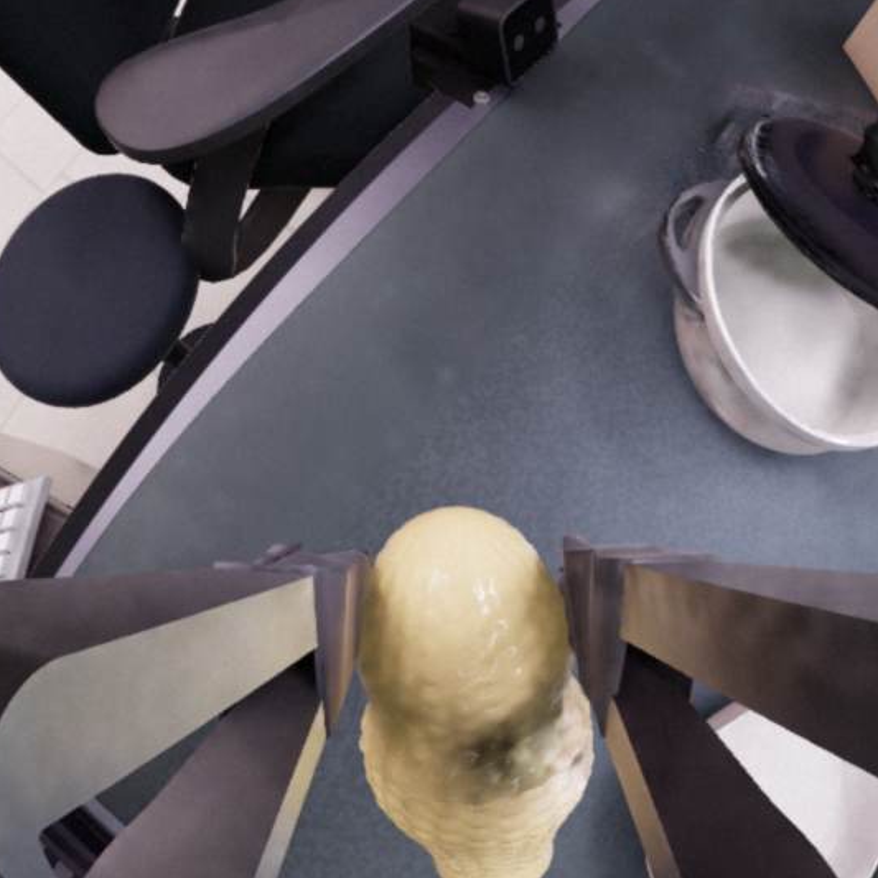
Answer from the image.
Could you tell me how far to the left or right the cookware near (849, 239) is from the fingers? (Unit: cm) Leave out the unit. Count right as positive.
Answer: 12.8
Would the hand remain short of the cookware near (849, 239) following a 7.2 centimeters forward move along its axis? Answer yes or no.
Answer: Yes
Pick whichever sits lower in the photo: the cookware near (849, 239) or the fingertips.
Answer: The fingertips
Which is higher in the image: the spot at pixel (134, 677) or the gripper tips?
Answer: The gripper tips
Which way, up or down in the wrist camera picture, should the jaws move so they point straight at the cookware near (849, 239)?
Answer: up
